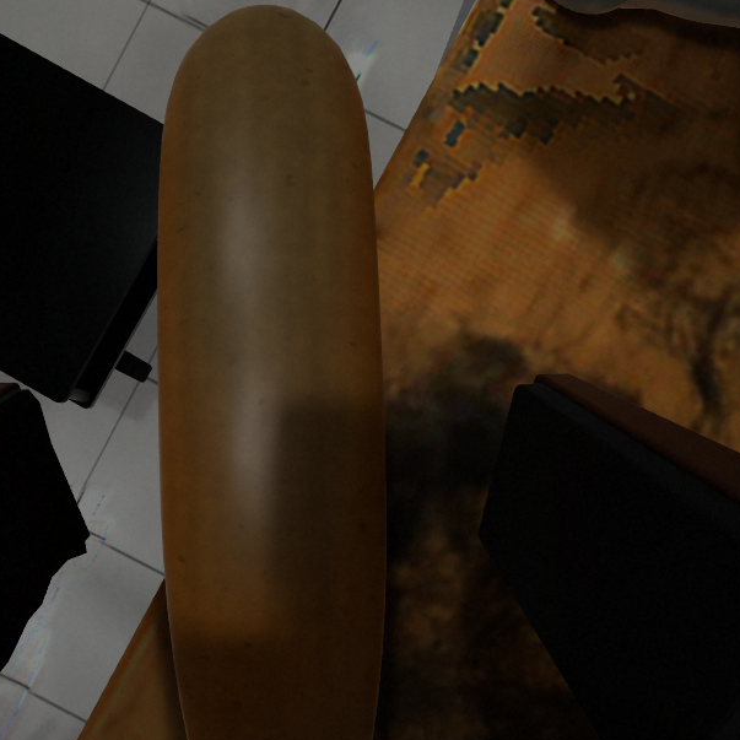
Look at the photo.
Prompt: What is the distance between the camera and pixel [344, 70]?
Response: It's 7.3 centimetres away.

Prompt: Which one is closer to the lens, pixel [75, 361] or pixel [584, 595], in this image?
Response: Going with pixel [584, 595].

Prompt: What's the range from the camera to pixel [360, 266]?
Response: Approximately 6.2 centimetres.

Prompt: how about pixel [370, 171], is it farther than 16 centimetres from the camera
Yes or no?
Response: No.

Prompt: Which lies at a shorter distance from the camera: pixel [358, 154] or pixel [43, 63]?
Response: Pixel [358, 154] is in front.

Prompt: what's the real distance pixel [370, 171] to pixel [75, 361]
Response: ~70.4 centimetres

